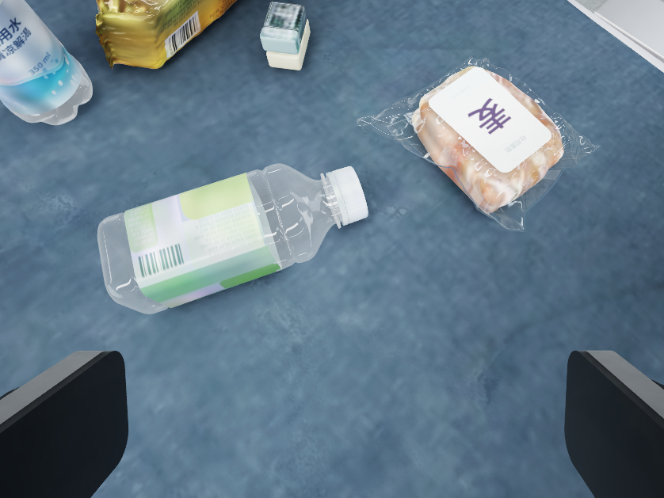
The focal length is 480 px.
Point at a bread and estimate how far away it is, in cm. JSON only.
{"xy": [511, 165], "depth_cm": 30.1}
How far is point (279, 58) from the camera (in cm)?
36.4
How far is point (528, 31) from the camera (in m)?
0.39
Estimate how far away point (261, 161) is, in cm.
34.7
